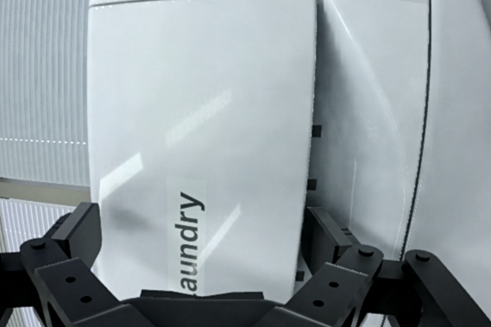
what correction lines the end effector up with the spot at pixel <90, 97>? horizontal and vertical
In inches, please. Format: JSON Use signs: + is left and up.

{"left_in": 1.8, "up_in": 2.1}

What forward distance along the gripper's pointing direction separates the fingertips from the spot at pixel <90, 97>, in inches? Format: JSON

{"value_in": 0.2}

